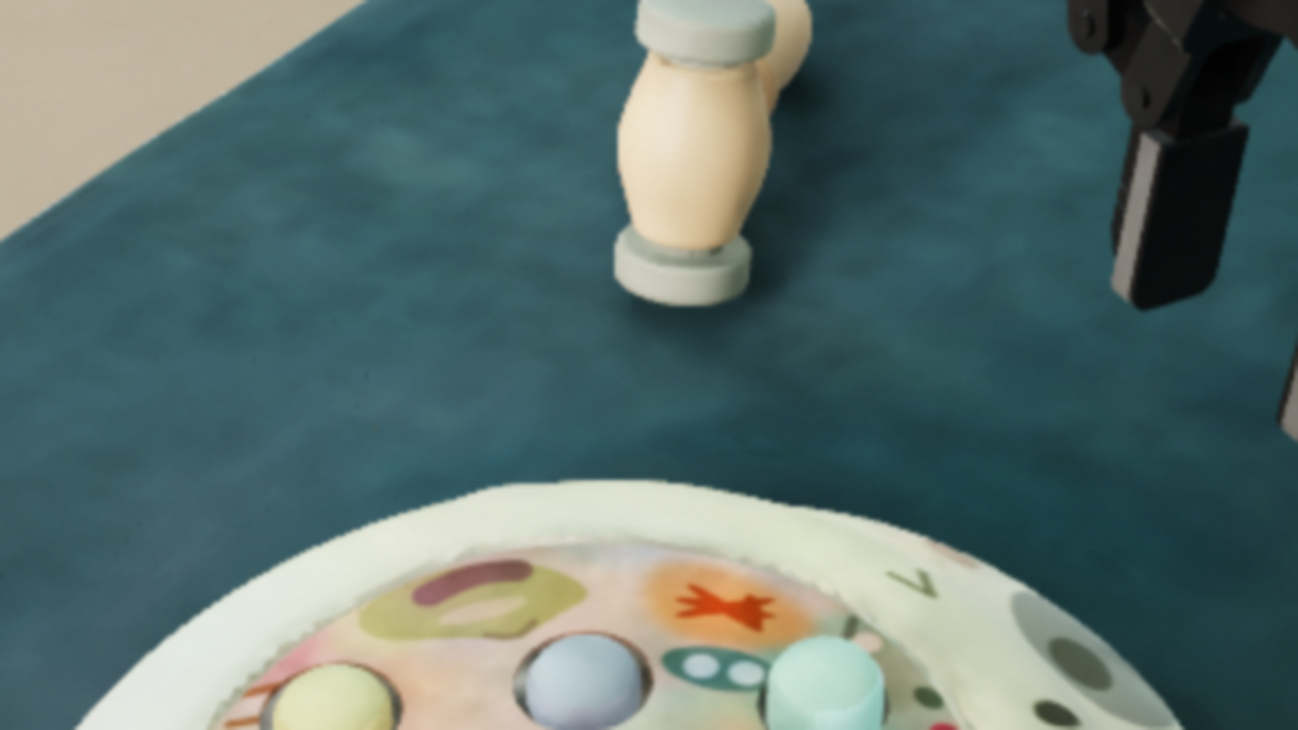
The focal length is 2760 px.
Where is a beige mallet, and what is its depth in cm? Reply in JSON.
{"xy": [704, 100], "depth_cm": 65.3}
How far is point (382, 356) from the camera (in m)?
0.66
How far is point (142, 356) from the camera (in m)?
0.66
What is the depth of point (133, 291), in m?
0.68
